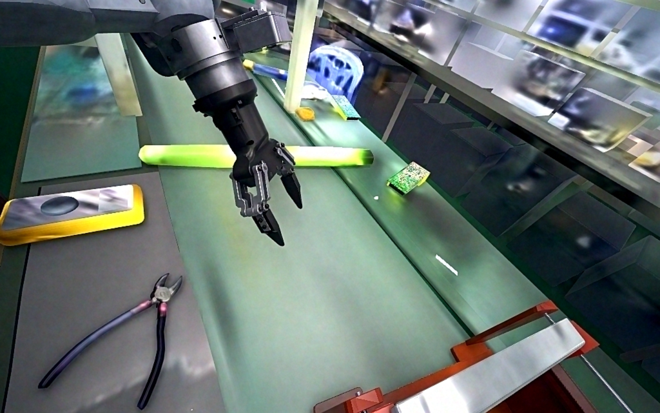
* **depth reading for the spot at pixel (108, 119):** 0.626 metres.
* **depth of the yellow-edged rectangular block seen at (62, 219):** 0.388 metres.
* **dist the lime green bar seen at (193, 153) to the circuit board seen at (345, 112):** 0.623 metres.
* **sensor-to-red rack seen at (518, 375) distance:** 0.251 metres.
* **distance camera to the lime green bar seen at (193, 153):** 0.566 metres.
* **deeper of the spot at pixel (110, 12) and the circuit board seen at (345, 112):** The circuit board seen at (345, 112).
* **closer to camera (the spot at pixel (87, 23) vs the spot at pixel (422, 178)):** The spot at pixel (87, 23).
